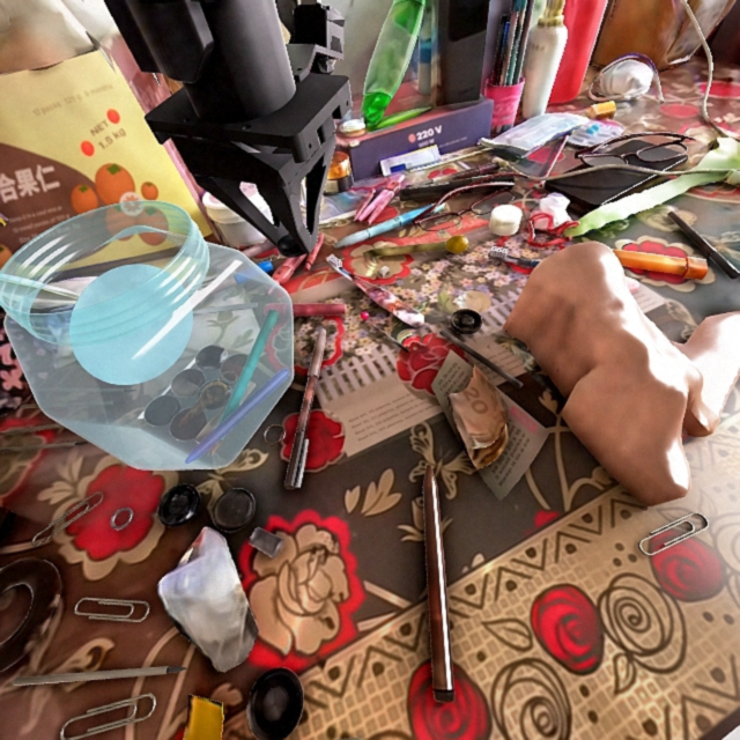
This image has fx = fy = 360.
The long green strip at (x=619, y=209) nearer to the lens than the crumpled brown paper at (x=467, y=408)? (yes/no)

No

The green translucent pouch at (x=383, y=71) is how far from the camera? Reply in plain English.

The depth is 0.425 m.

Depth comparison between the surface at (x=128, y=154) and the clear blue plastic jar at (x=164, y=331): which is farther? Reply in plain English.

The surface at (x=128, y=154) sits farther back.

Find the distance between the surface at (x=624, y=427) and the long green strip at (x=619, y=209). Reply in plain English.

Just about 0.285 m.

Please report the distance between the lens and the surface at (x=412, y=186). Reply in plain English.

It's about 0.442 m away.

